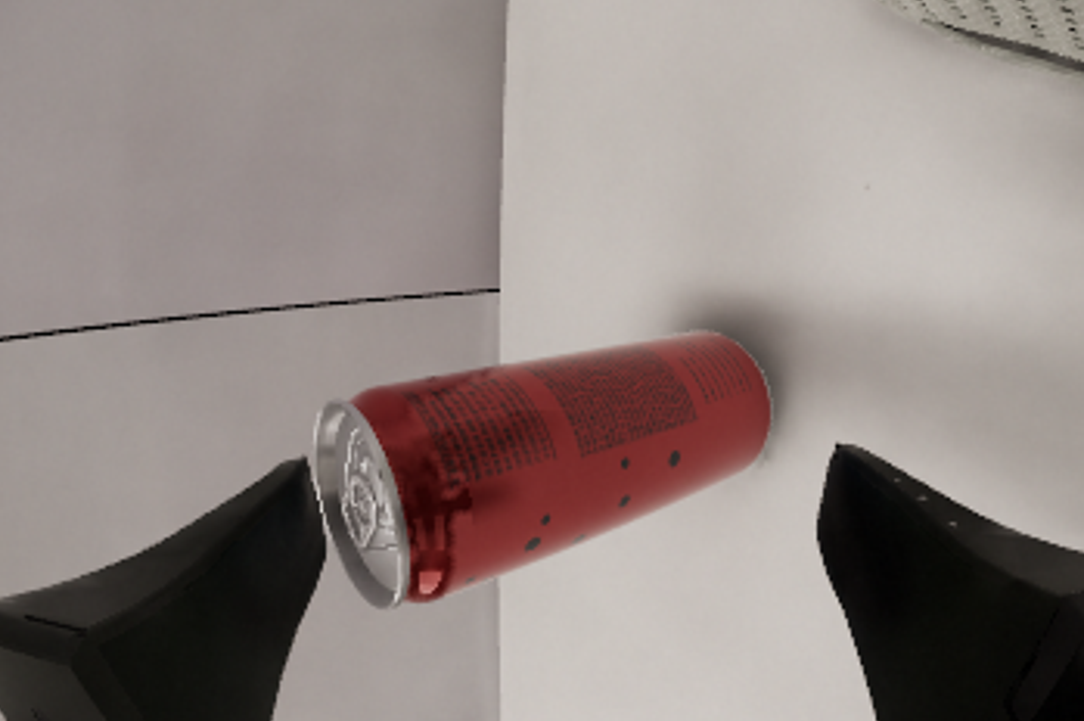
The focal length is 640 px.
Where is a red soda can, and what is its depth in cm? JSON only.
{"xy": [448, 523], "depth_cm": 13.5}
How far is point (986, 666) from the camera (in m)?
0.062
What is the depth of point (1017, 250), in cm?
14.8
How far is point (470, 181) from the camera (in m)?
0.323
